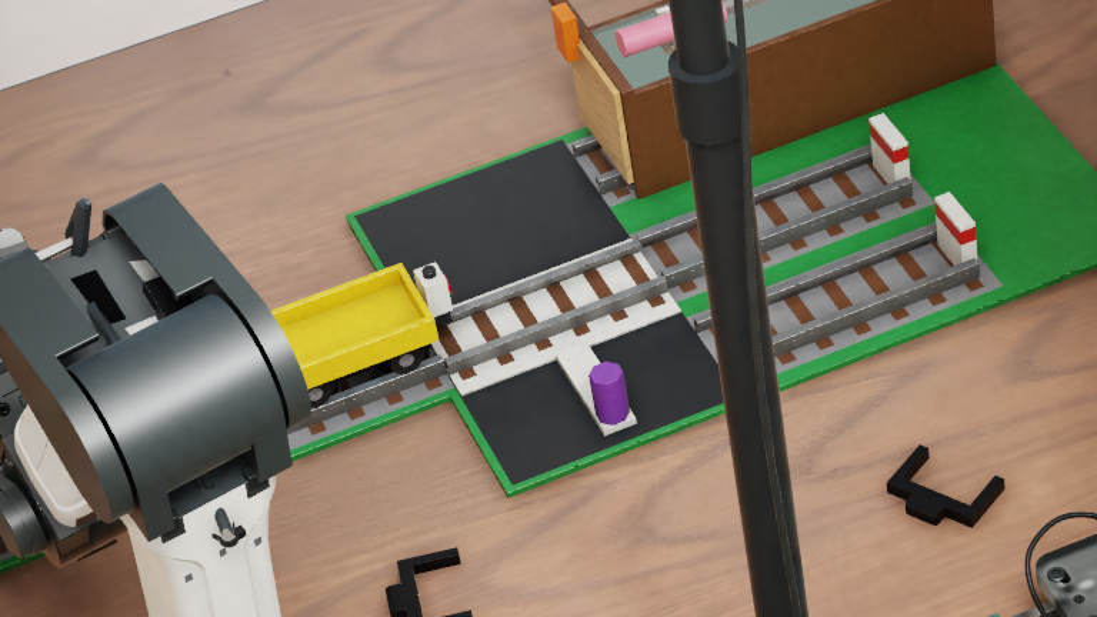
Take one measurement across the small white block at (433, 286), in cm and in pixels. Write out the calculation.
Physical size ~ 3.1 cm
Endpoints: (425, 265), (443, 313)
Size in pixels = sqrt((443 - 425)**2 + (313 - 265)**2) = 51 px
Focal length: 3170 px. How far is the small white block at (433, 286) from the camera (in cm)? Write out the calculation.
Depth = focal length * physical size / size in pixels = 3170 * 3.1 / 51 = 192.7 cm
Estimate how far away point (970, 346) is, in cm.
179.9
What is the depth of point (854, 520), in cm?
171.2
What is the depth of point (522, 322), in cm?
185.6
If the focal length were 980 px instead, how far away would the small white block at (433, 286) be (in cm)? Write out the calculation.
Depth = focal length * physical size / size in pixels = 980 * 3.1 / 51 = 59.6 cm
